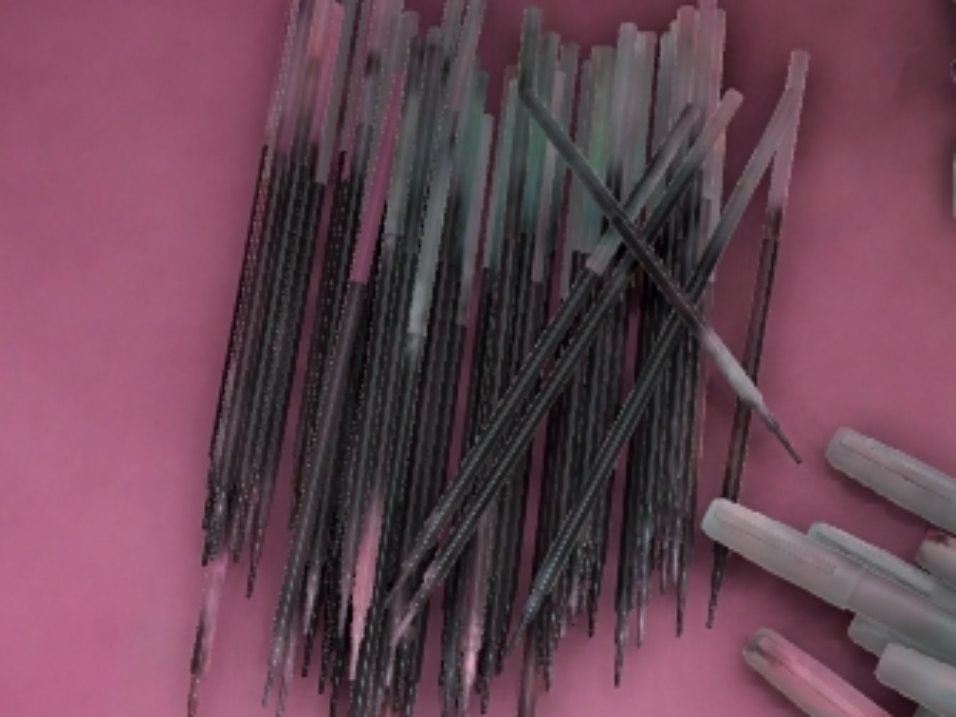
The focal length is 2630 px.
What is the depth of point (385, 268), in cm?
57.9
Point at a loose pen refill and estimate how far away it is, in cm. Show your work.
Position in the image: (473, 468)
Endpoints: (384, 607), (617, 230)
Apparent span = √((617 − 384)² + (607 − 230)²) = 443 px
Real span ≈ 9.8 cm
Depth = focal length × real span / apparent span = 2630 × 9.8 / 443 = 58.2 cm
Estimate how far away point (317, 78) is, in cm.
60.0
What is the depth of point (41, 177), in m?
0.609
